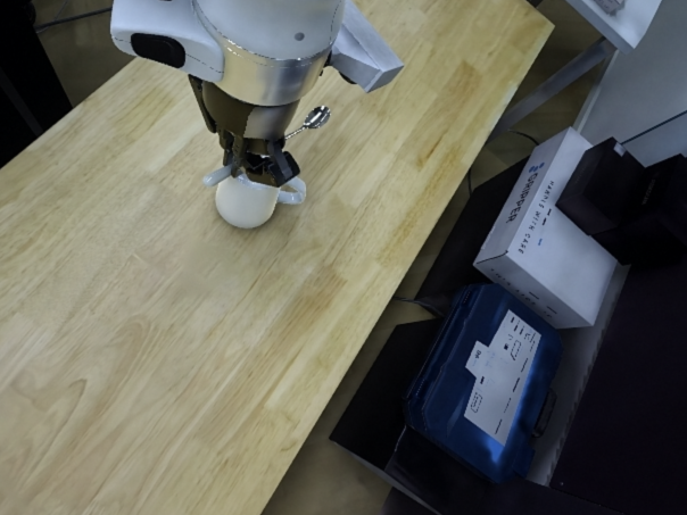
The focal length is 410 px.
Query: Depth to the blue case located at [498, 403], please. Give it in cm. Round it. Format: JSON
Result: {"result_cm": 90}
Query: Does the camera see the black box located at [662, 227] from a shorter distance than the spoon located at [313, 118]? Format: JSON
Result: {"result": false}
Query: depth of the point at [222, 79]
Give it in cm. Round it. Format: JSON
Result: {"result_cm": 25}
